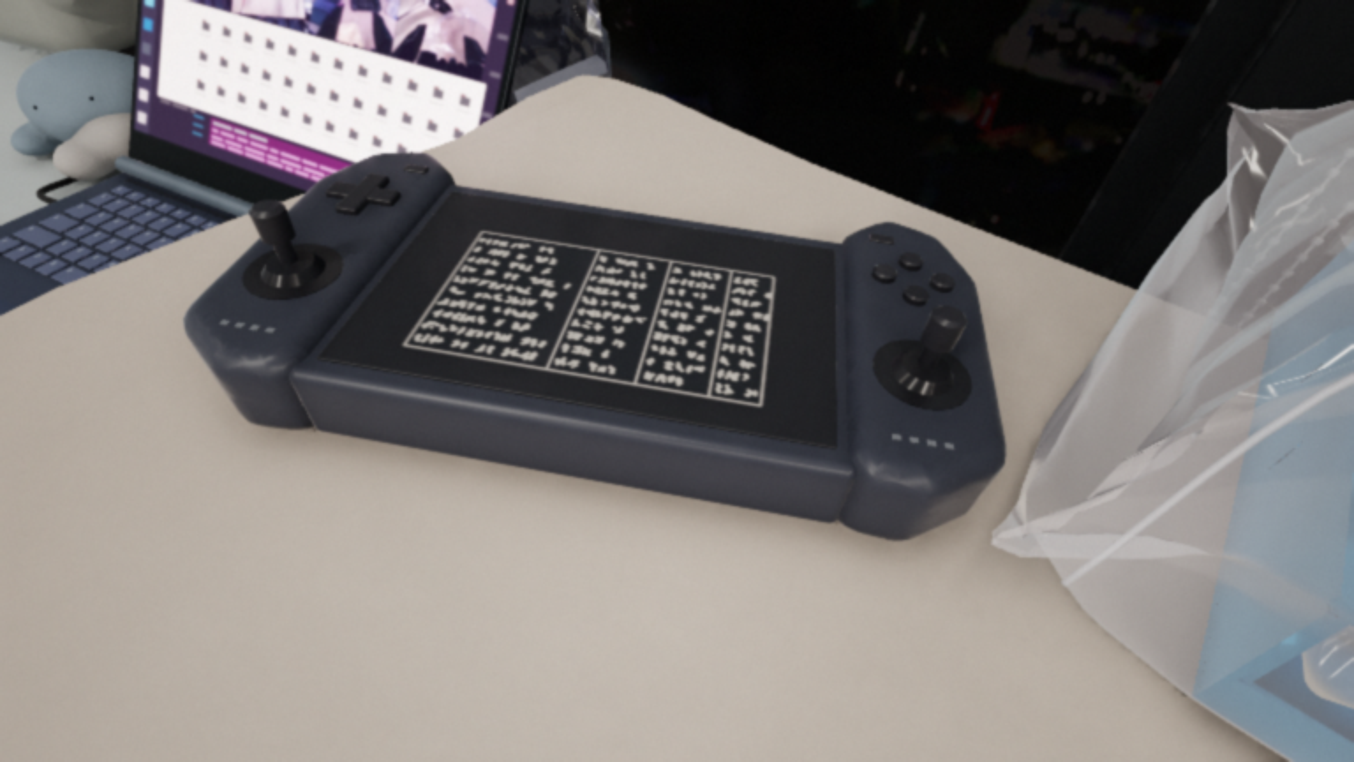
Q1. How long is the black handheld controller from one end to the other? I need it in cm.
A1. 20.5

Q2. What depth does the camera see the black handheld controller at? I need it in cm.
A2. 17.4

